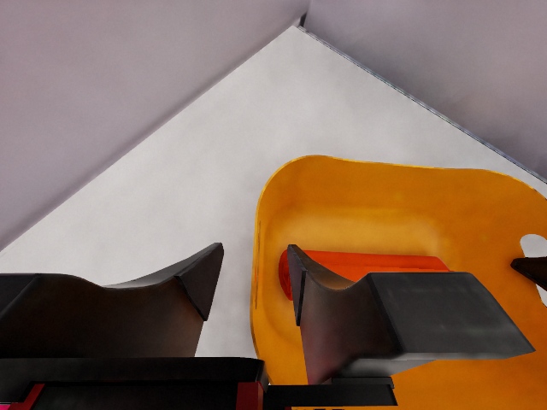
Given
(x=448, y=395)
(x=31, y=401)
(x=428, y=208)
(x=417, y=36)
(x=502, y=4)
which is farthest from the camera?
(x=417, y=36)

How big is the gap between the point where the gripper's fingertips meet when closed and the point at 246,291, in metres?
0.150

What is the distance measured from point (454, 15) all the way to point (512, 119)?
9.47 inches

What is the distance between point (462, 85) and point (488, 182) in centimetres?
32.9

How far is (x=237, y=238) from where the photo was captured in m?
0.283

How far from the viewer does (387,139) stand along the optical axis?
378mm

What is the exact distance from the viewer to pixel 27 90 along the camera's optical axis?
0.589 ft

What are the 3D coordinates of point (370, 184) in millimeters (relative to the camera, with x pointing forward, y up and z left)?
(248, 26, -121)

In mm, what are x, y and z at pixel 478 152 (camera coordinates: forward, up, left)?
(397, 105, -408)

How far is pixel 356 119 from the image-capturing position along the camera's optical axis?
1.263ft

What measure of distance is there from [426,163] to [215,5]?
426 mm

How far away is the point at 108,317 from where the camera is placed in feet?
0.166

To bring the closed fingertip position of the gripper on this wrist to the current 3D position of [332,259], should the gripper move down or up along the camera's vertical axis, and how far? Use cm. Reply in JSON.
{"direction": "down", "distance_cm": 4.2}

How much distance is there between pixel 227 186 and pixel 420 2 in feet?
1.607

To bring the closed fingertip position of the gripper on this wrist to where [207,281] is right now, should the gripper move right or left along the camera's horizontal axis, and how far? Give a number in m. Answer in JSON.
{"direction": "left", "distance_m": 0.025}

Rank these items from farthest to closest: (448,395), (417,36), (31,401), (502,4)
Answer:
(417,36) → (502,4) → (448,395) → (31,401)

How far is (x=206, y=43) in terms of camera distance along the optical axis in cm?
30.0

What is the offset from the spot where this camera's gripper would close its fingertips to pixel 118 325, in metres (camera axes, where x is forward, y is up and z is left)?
(-0.090, -0.007, 0.028)

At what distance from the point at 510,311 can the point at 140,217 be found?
47.1 centimetres

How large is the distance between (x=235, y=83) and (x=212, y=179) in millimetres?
204

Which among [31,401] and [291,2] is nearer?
[31,401]

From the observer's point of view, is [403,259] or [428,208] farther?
[428,208]

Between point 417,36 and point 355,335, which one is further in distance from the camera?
point 417,36

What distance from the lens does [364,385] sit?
6.3 cm

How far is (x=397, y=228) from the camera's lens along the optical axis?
1.035 ft

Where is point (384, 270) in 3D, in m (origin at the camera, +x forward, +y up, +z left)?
(0.247, -0.081, -0.137)

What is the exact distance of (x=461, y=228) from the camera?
0.281m
